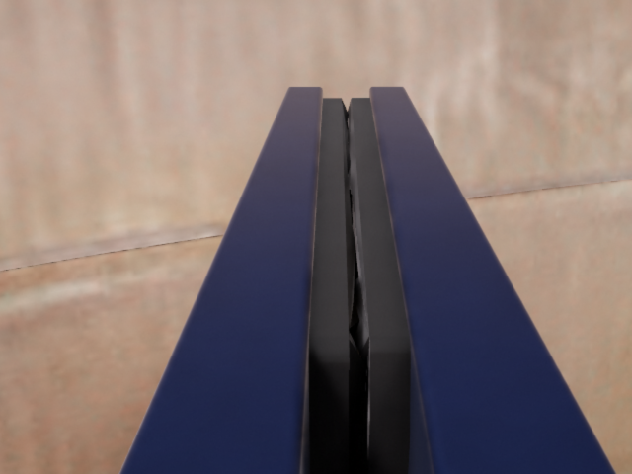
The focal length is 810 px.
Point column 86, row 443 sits 6.3 inches from the camera.
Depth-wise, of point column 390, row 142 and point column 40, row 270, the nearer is point column 390, row 142.
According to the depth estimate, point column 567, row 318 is 7.2 inches from the camera.
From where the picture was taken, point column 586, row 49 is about 6.4 inches away.
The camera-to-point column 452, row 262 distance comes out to 1.8 inches.
